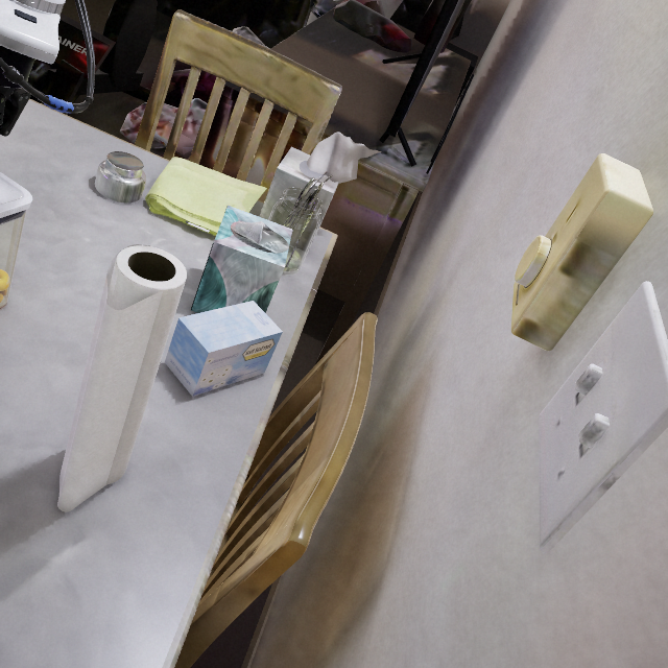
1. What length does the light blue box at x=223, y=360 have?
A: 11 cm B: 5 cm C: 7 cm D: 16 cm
D: 16 cm
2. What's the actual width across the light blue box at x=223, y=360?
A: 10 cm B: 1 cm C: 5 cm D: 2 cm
A: 10 cm
